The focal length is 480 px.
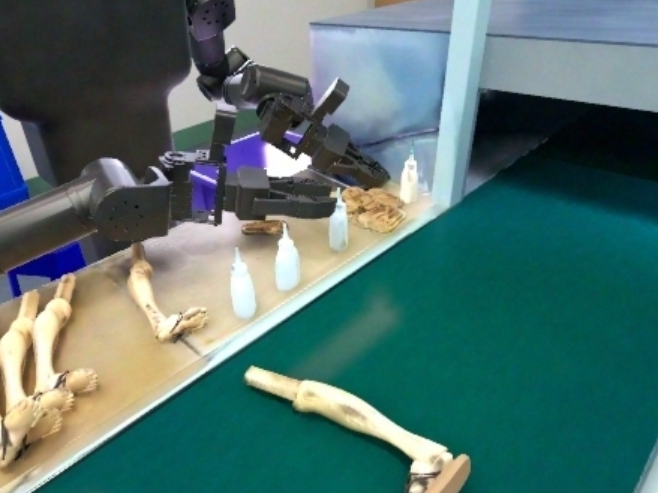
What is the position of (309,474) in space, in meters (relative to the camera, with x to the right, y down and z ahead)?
(-0.020, 0.217, 0.449)

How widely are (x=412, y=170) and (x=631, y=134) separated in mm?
640

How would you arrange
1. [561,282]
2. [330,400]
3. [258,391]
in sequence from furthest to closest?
[561,282] > [258,391] > [330,400]

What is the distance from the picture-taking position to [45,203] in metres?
0.585

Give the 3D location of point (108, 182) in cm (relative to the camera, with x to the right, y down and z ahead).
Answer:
(-28.6, -8.3, 59.3)

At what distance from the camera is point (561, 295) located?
68.2cm

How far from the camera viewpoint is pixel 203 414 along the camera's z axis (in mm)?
505

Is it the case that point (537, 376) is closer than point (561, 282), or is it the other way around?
point (537, 376)

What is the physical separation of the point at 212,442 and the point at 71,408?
170 millimetres

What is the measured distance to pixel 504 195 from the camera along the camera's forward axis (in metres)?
0.942

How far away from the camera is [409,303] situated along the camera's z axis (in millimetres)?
668

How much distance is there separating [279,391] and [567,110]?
1228mm

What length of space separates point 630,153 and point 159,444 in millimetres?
1100

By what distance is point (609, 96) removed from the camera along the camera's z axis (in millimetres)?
703

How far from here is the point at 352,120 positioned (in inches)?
39.77

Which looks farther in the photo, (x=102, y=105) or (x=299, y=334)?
(x=102, y=105)

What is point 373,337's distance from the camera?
0.610 m
